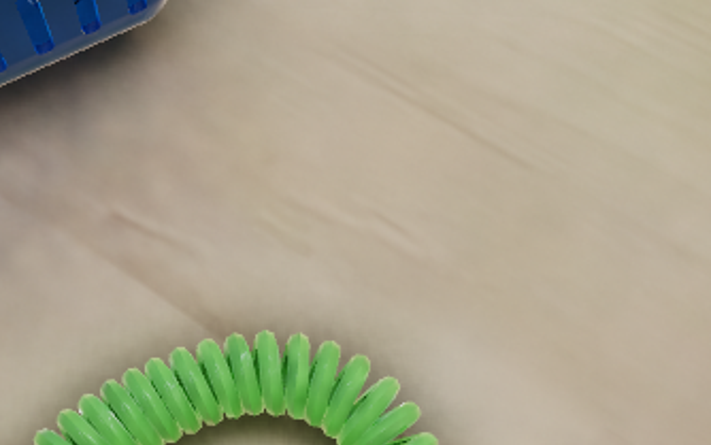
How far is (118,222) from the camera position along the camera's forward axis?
0.366 feet

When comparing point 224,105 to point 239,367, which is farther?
point 224,105

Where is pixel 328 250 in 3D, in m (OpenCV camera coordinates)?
(-0.004, 0.004, 0.113)

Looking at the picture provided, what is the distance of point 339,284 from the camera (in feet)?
0.36

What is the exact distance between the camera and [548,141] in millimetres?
124

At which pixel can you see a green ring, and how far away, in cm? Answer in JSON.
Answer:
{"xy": [182, 401], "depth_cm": 9.1}

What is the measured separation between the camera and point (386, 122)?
123mm

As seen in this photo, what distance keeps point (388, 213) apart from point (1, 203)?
0.06 metres

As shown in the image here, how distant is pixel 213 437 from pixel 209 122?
1.86 inches

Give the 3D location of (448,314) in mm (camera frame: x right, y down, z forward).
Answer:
(12, 13, 110)

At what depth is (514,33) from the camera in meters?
0.13

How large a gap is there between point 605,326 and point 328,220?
4.0 cm

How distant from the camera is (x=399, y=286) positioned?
111 mm

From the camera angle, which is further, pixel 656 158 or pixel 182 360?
pixel 656 158

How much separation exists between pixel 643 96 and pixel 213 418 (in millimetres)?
80

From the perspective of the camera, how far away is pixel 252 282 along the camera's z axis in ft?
0.36

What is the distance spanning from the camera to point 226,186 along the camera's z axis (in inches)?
4.55
